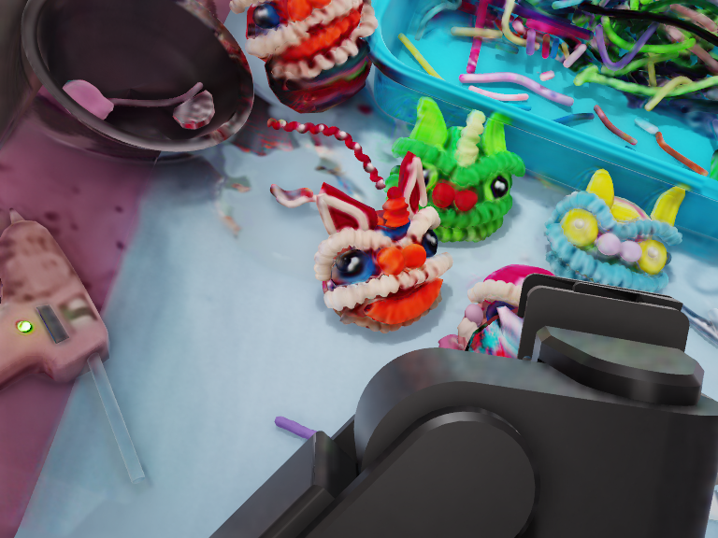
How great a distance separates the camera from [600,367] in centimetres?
27.8

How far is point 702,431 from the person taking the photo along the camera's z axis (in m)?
0.27

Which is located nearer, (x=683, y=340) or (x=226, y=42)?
(x=683, y=340)

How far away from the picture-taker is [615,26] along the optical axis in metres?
0.72

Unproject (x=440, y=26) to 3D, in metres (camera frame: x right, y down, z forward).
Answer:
(0.066, -0.197, 0.733)

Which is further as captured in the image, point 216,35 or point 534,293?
point 216,35

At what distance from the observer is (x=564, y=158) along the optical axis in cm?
63.8

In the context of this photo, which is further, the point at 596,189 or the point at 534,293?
the point at 596,189

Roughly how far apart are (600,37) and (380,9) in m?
0.18

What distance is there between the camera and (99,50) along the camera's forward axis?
608mm

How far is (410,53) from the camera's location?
0.71 meters

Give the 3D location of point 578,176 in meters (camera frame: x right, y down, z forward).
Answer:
(0.158, -0.066, 0.651)

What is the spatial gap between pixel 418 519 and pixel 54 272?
32.4cm

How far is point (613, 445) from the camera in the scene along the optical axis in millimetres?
262

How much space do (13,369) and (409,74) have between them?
0.31 meters

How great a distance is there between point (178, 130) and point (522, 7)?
29.7 cm

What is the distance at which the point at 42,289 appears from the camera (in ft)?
1.64

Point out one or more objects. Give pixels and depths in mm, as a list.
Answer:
- mauve pipe cleaner offcut [541, 92]: 709 mm
